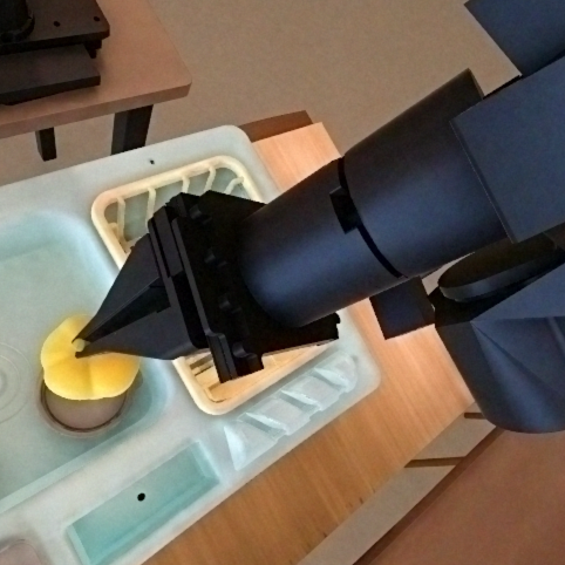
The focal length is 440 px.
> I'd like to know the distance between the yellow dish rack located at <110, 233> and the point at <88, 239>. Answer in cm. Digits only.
2.0
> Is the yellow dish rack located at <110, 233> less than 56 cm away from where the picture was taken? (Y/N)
Y
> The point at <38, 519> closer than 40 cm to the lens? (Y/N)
Y
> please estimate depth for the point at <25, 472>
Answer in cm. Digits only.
29.4
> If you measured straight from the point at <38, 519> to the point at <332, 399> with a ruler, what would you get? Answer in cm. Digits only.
20.7
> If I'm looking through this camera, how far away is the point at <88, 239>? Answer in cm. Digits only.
31.2
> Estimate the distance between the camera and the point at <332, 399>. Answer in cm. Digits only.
33.1
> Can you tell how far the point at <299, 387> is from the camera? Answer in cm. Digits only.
32.0
